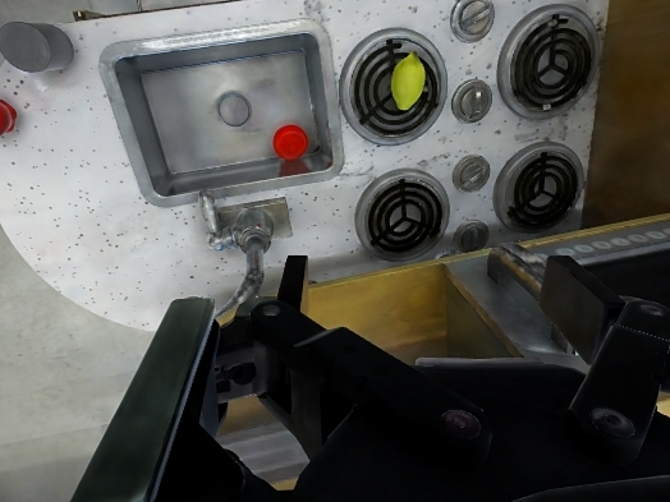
* **direct distance the stove knob at [468, 17]–the sink basin at [228, 76]:** 29.9 centimetres
* **estimated 3D distance, point [278, 470] to the yellow green lemon toy at [412, 77]:** 41.6 centimetres
* **depth at the stove knob at [468, 17]:** 51.3 centimetres
* **point [416, 480] depth from viewpoint:** 6.9 centimetres
* **viewer distance to the grey cylinder at [55, 45]:** 43.2 centimetres
* **estimated depth of the tap lever at [209, 212]:** 53.3 centimetres
